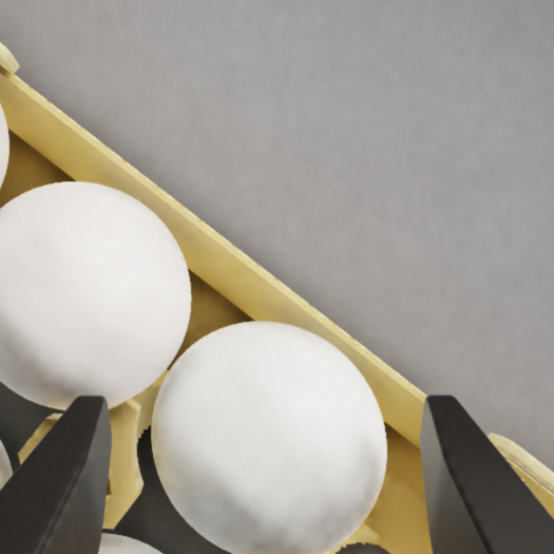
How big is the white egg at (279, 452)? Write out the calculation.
Actual size ≈ 4.1 cm
Edge pixels: (181, 354), (356, 529)
Size in pixels = √((356 - 181)² + (529 - 354)²) = 247 px
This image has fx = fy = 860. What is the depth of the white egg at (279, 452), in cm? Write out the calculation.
Distance from the camera = focal length × actual size / size in pixels = 860 × 4.1 / 247 = 14.3 cm
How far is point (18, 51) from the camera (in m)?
0.189
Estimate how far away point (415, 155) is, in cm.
19.4
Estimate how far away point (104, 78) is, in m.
0.190
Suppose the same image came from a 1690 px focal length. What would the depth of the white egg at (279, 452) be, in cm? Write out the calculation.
Distance from the camera = focal length × actual size / size in pixels = 1690 × 4.1 / 247 = 28.1 cm
